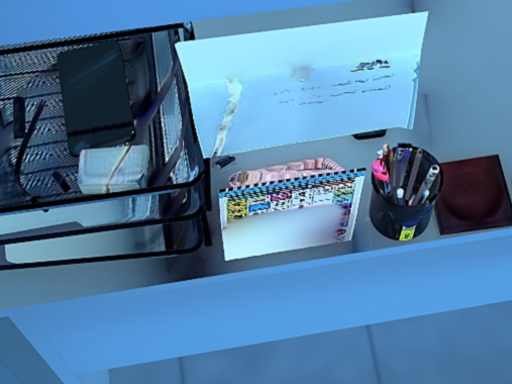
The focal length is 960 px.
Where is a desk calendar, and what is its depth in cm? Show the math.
Location: (282, 226)
Endpoints: (221, 225), (358, 203)
Size in the image = √((358 − 221)² + (225 − 203)²) = 139 px
Physical size ≈ 16.2 cm
Distance = focal length × physical size ÷ size in the image = 960 × 16.2 ÷ 139 = 111.9 cm
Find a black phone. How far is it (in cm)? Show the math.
Location: (97, 84)
Endpoints: (62, 104), (129, 92)
Size in the image = √((129 − 62)² + (104 − 92)²) = 68 px
Physical size ≈ 7.7 cm
Distance = focal length × physical size ÷ size in the image = 960 × 7.7 ÷ 68 = 108.7 cm
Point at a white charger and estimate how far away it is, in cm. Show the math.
Location: (93, 174)
Endpoints: (78, 172), (149, 167)
Size in the image = √((149 − 78)² + (172 − 167)²) = 71 px
Physical size ≈ 7.7 cm
Distance = focal length × physical size ÷ size in the image = 960 × 7.7 ÷ 71 = 104.1 cm
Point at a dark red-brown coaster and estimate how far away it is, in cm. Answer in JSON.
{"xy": [486, 197], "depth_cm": 126.0}
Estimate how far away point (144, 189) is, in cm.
103.2
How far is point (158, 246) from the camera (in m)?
1.184
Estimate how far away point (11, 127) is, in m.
1.110
